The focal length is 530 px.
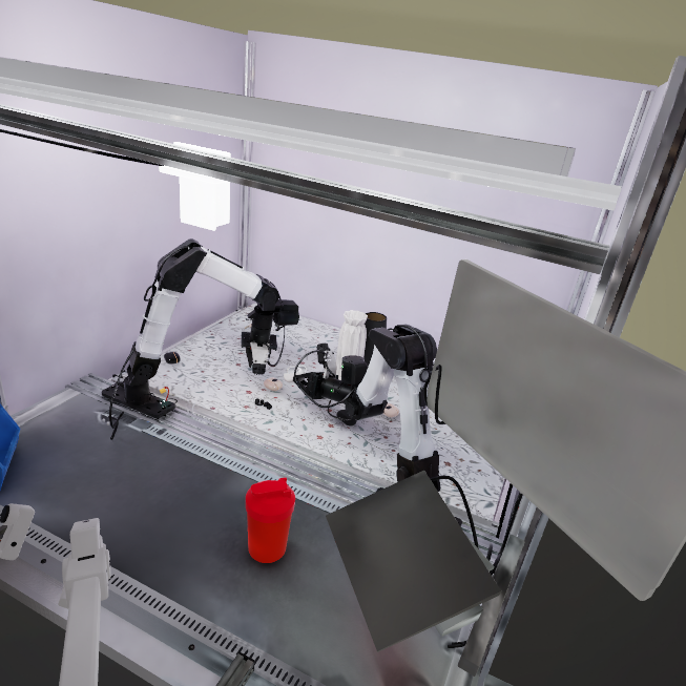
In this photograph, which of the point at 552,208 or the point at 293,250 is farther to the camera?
the point at 293,250

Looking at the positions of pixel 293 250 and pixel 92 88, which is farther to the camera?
pixel 293 250

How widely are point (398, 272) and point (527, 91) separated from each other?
2.195 ft

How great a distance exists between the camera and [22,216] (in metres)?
1.25

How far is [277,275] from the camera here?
206.6 centimetres

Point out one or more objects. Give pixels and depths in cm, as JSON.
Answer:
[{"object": "red shaker bottle", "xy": [272, 516], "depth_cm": 96.3}]

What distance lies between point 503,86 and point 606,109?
28.4 centimetres

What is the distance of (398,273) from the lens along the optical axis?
1849mm

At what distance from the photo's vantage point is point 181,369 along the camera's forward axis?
163.6 centimetres

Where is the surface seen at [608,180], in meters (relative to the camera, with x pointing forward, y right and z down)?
(1.470, 0.742, -0.455)

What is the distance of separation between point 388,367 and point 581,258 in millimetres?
589

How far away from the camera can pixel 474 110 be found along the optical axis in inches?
61.19

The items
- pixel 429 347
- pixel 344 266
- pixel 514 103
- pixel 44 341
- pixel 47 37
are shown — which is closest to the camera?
pixel 429 347

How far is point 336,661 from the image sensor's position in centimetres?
87.5

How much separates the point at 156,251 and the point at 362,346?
2.340 feet

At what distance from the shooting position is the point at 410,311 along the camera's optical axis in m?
1.88

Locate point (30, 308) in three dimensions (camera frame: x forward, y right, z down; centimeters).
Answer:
(133.4, -77.8, -8.7)

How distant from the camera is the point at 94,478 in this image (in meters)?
1.19
